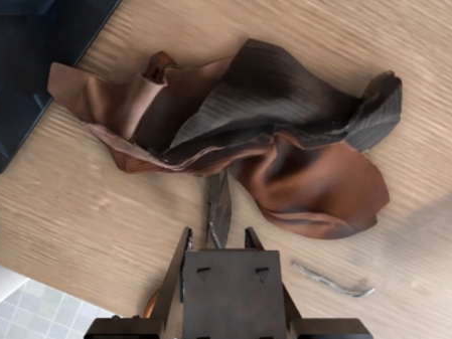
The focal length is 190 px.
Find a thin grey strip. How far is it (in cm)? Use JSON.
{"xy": [308, 274], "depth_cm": 18.5}
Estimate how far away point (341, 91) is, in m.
0.158
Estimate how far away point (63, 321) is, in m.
1.040
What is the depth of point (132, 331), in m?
0.069
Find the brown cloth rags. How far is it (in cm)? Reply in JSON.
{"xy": [309, 111], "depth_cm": 14.1}
